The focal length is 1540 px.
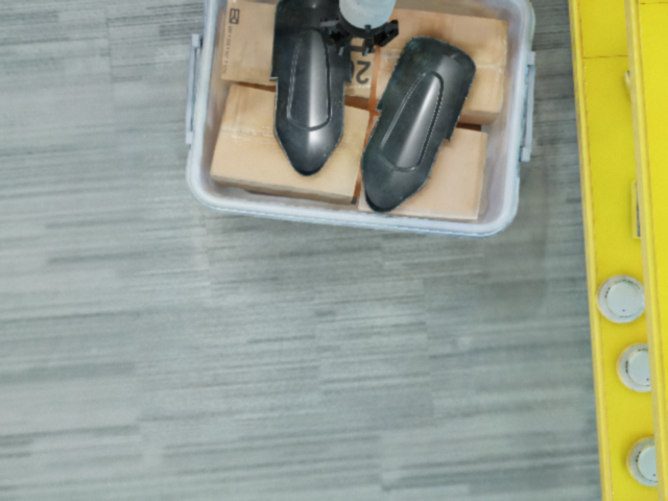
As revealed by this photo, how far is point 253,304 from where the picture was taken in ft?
10.714

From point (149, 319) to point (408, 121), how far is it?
830 mm

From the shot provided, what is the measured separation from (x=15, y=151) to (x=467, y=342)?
104.2 centimetres

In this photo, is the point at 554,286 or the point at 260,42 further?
the point at 554,286

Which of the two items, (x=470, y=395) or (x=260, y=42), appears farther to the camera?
(x=470, y=395)

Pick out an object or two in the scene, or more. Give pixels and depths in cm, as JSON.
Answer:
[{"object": "black plastic shell", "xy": [437, 66], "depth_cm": 274.2}]

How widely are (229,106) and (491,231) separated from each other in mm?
517

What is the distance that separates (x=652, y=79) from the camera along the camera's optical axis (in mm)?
2526

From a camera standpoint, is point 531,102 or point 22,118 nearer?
point 531,102

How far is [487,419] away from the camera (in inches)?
128.45

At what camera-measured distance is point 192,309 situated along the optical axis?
3263mm

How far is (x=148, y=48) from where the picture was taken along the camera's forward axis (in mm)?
3285

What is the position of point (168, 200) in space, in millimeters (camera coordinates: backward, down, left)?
(-3272, -105, 351)

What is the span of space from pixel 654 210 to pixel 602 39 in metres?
0.655

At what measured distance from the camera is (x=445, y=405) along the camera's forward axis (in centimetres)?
326.2

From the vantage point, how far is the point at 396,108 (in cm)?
273.7

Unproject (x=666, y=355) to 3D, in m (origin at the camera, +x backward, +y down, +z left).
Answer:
(-2.511, 0.171, -0.542)

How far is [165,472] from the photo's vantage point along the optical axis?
324.8 centimetres
